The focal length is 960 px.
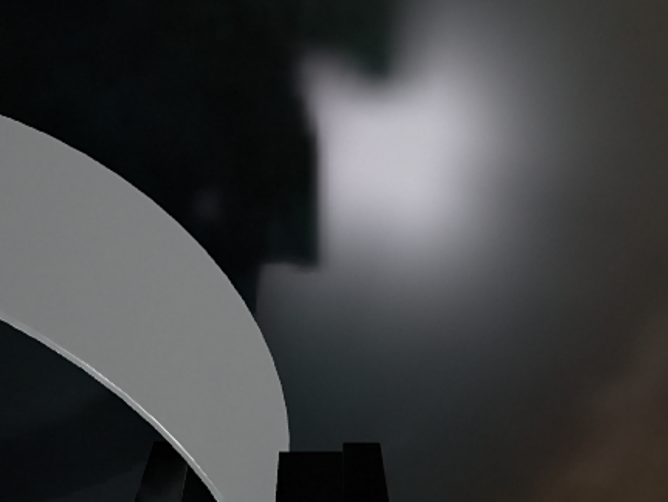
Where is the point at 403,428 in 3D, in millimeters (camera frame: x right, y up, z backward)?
(12, -32, -170)

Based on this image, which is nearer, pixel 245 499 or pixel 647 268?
pixel 245 499

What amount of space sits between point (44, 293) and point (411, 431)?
0.097 m

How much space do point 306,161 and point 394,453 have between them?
0.197 feet

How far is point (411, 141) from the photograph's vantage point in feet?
0.466

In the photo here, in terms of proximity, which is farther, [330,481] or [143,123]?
[143,123]

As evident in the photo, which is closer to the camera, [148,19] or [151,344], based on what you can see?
[151,344]

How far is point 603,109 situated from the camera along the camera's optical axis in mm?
141

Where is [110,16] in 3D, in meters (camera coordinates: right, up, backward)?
(-0.031, 0.032, -0.131)

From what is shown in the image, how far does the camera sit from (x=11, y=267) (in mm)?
87

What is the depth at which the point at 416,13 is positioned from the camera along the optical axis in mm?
132

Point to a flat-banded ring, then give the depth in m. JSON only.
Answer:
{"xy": [183, 340], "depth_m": 0.099}

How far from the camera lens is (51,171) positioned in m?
0.103

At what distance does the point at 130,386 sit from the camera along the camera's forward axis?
8.7cm

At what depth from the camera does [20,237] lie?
0.298 feet

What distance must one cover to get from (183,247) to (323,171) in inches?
1.50

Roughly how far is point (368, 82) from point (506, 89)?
20 mm

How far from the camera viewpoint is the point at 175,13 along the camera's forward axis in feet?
0.429
